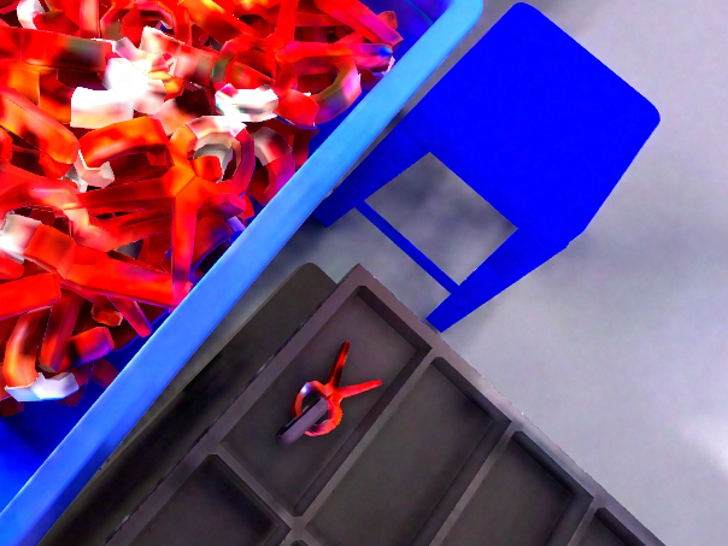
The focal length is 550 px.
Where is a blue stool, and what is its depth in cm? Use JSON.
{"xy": [499, 123], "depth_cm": 75.3}
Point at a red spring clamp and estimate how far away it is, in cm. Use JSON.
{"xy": [98, 230], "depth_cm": 21.4}
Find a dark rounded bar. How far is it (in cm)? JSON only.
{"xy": [316, 407], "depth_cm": 45.2}
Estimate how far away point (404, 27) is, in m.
0.30
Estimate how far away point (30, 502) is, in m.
0.17
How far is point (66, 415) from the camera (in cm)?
30.5
